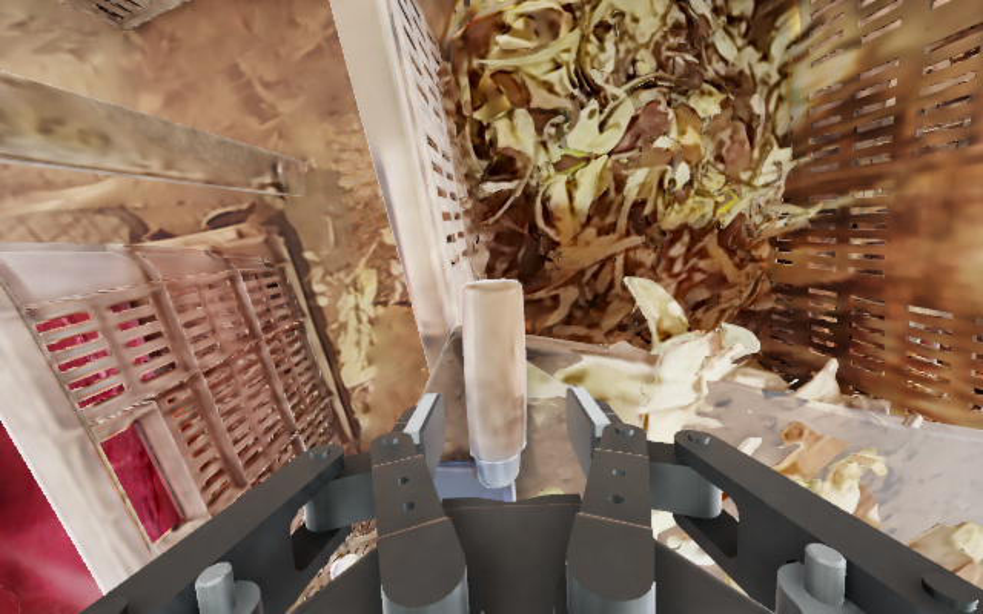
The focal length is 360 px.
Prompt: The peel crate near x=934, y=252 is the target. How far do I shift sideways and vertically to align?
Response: Right: 295 millimeters, then up: 70 millimeters

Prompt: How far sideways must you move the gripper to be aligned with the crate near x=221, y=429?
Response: Left: 234 millimeters

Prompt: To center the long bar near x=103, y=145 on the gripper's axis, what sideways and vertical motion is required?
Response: Left: 230 millimeters, then up: 130 millimeters

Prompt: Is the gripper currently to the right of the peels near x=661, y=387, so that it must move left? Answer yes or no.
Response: No

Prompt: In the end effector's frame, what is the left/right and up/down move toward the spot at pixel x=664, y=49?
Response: Right: 135 millimeters, then up: 238 millimeters

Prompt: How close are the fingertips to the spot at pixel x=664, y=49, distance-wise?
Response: 327 millimeters

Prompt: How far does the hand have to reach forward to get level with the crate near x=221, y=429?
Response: 142 millimeters

